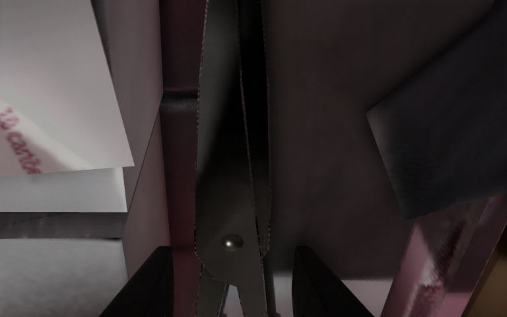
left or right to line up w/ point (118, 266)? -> left
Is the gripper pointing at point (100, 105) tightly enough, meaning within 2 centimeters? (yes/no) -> no
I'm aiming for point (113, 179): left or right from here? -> left
